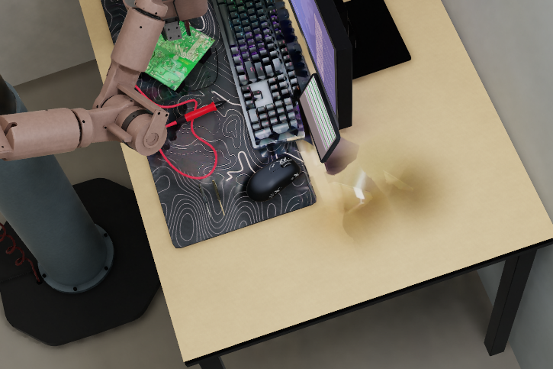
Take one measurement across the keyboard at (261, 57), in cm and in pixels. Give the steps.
Physical size: about 12.8 cm
Edge pixels: (230, 66), (288, 50)
Apparent size = sqrt((288 - 230)^2 + (66 - 50)^2) = 60 px
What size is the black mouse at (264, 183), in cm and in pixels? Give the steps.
Physical size: about 11.9 cm
Edge pixels: (248, 197), (294, 160)
Apparent size = sqrt((294 - 248)^2 + (197 - 160)^2) = 59 px
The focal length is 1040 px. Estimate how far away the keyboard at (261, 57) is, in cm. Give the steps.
Depth = focal length * physical size / apparent size = 1040 * 12.8 / 60 = 221.9 cm
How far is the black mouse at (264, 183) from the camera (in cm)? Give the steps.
Depth = focal length * physical size / apparent size = 1040 * 11.9 / 59 = 209.8 cm
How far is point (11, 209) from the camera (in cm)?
238.0
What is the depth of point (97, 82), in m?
3.15
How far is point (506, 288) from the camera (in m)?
2.25
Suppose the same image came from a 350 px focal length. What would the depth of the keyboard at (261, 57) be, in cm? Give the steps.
Depth = focal length * physical size / apparent size = 350 * 12.8 / 60 = 74.7 cm
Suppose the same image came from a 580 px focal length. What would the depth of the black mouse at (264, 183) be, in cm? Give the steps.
Depth = focal length * physical size / apparent size = 580 * 11.9 / 59 = 117.0 cm
